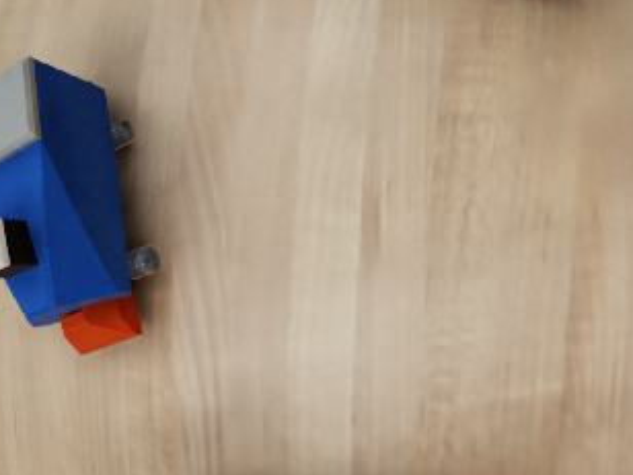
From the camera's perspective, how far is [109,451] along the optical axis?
26.0 centimetres

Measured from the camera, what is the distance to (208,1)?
10.11 inches

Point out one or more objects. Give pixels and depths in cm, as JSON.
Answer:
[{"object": "blue toy", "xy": [60, 169], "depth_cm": 21.2}]

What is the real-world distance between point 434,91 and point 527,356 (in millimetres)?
106

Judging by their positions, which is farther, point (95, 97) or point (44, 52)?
point (44, 52)

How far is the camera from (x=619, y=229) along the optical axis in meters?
0.20

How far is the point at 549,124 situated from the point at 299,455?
0.525 feet

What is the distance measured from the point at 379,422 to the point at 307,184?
0.311ft

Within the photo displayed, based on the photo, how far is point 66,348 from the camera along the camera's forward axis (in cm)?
26.8

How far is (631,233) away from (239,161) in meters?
0.15

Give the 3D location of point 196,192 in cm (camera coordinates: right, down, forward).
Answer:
(-5.0, -1.9, 25.2)

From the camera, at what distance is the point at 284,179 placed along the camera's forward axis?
0.24m

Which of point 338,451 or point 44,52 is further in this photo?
point 44,52

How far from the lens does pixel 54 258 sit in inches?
8.29

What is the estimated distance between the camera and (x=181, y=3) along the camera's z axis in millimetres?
261

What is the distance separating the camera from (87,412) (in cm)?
26.4

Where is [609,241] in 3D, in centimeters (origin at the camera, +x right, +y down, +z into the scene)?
(10.5, 0.0, 20.4)
